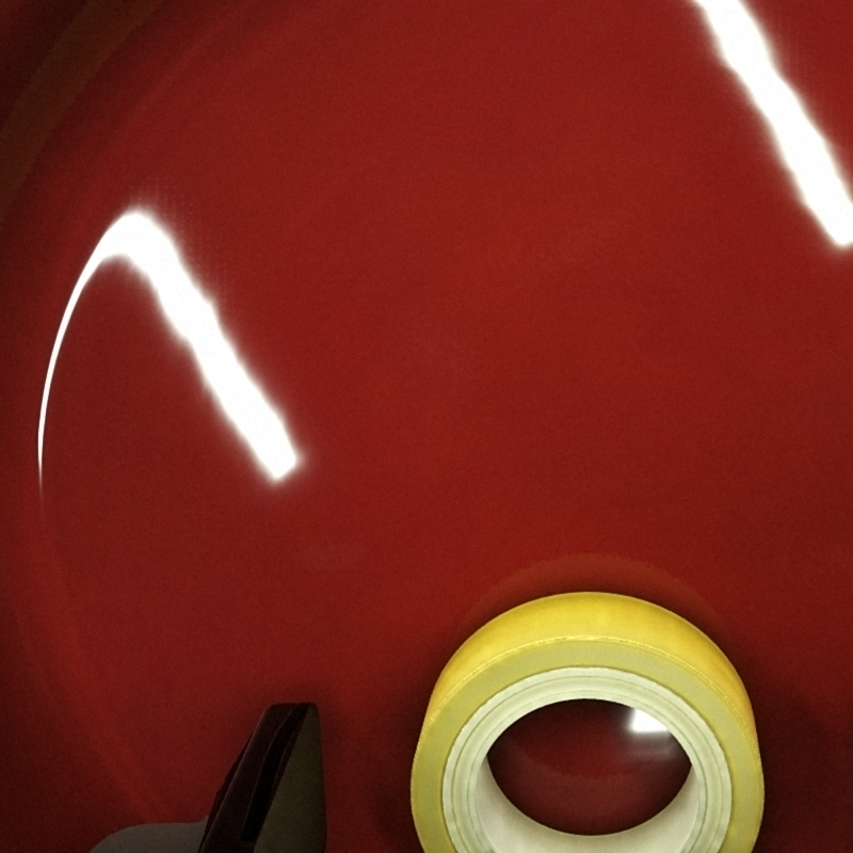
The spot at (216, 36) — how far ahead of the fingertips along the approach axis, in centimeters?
About 0.6 centimeters
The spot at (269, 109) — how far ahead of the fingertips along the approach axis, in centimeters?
About 0.6 centimeters
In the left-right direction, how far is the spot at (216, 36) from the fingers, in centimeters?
Left by 4.5 centimeters
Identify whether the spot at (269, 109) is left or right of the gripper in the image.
Left
